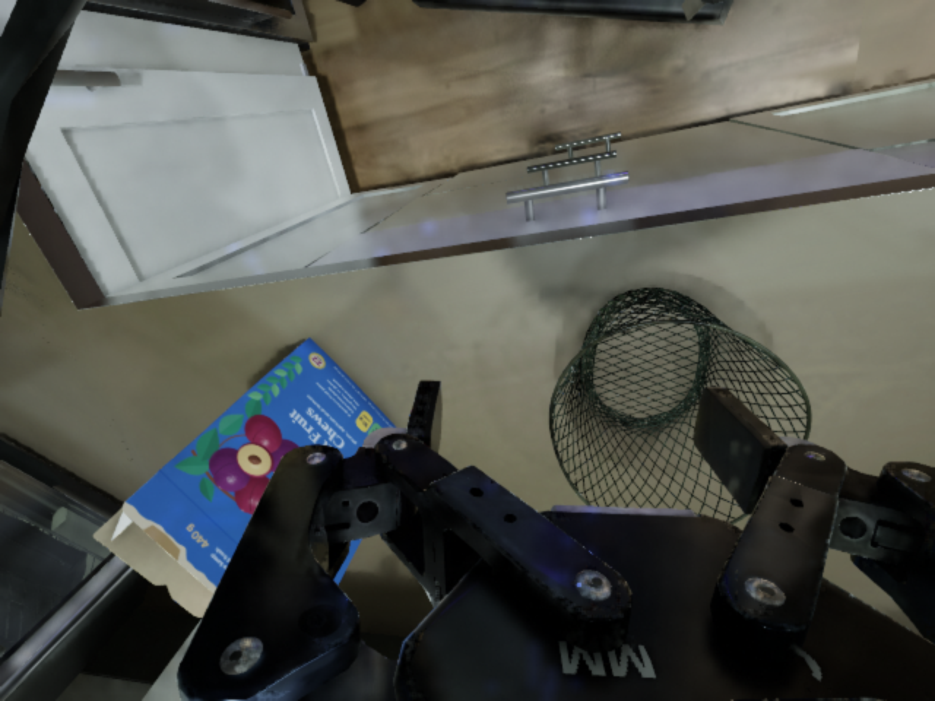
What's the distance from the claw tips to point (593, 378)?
Roughly 29.9 centimetres.

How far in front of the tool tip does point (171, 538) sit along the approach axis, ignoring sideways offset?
Roughly 8.6 centimetres.

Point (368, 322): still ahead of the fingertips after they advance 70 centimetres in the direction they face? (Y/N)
N.

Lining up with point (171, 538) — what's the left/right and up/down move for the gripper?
Left 23.2 centimetres, down 15.1 centimetres.

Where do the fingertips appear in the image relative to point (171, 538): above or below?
Above.

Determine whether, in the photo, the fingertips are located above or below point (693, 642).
Above.

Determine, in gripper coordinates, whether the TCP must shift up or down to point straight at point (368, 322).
Down.

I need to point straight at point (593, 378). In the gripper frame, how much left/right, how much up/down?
Right 8.1 centimetres, down 11.3 centimetres.

